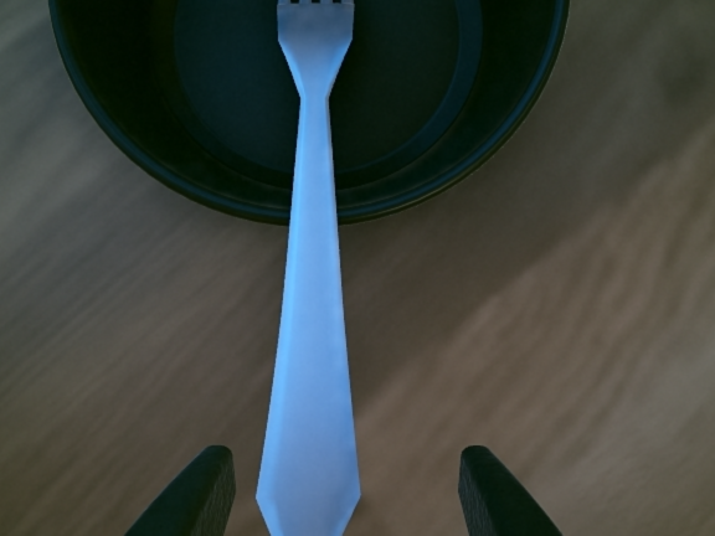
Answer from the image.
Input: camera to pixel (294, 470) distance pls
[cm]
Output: 13.4 cm
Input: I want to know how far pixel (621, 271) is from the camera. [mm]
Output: 221 mm
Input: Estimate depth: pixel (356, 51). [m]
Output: 0.222 m
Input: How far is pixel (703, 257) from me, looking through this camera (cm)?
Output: 22.2 cm
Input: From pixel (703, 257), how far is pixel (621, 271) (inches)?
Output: 1.0 in
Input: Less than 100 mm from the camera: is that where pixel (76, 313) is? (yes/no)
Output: no
